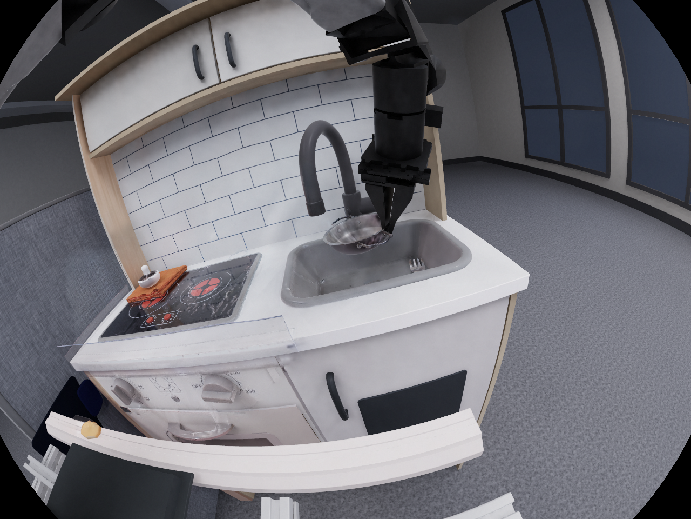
Please give distance of the cupboard door at column 135, row 88 from the orange folded cloth at column 156, row 291. A rough figure will do. Answer: Around 14 inches.
Please compute the straight-line distance between the silver metal pan at column 357, row 235 and the oven knob at column 214, row 393. A rough figure will do. Answer: Around 12 inches.
I'm trying to tell which is farther from the camera, the surface at column 455, row 270 or the orange folded cloth at column 156, row 291. Answer: The orange folded cloth at column 156, row 291.
Report the depth value at the cupboard door at column 135, row 88. A rough figure will do. Answer: Around 11 inches.
